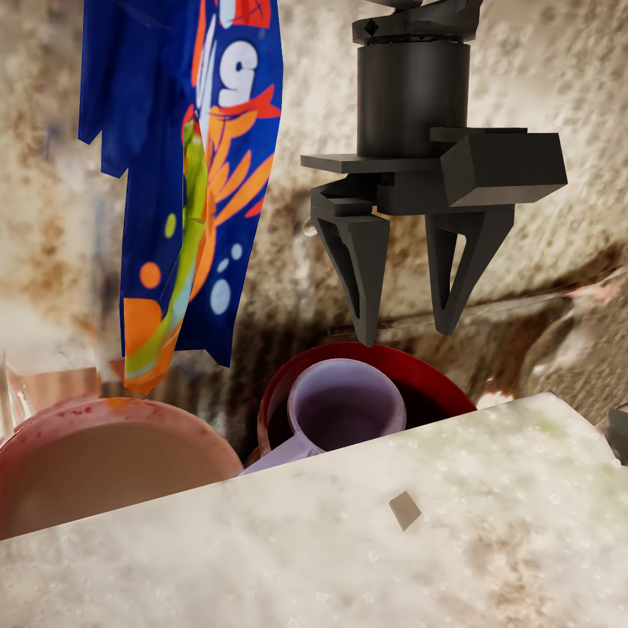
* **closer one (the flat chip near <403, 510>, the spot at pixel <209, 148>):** the flat chip near <403, 510>
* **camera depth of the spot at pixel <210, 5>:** 0.679 m
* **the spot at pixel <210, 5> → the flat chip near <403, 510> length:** 0.502 m
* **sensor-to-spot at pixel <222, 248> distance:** 0.852 m
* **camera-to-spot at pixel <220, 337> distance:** 0.922 m
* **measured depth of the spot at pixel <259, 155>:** 0.809 m
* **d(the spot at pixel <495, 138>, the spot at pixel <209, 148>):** 0.530 m
